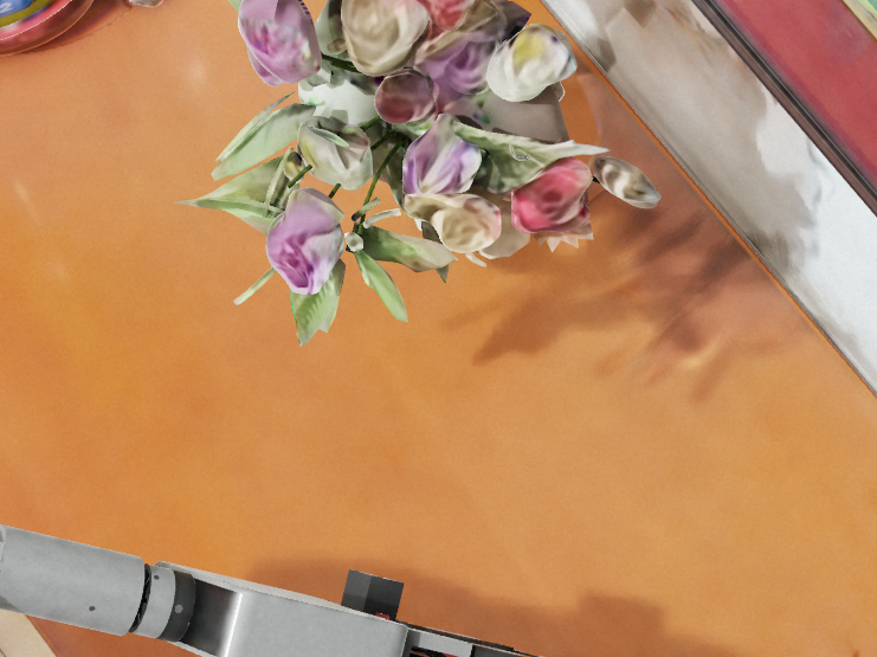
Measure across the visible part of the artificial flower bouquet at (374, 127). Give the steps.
Real size: about 26.1 cm
Endpoints: (210, 208), (565, 35)
Size in the image = sqrt((565 - 210)^2 + (208 - 35)^2) = 395 px
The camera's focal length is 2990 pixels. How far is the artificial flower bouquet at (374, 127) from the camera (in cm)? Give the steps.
Depth = focal length * real size / size in the image = 2990 * 26.1 / 395 = 197.6 cm
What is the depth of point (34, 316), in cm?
212.4
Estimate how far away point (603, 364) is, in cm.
214.0
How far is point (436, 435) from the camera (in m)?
2.113
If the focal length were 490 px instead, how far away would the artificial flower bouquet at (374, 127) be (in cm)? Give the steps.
Depth = focal length * real size / size in the image = 490 * 26.1 / 395 = 32.4 cm
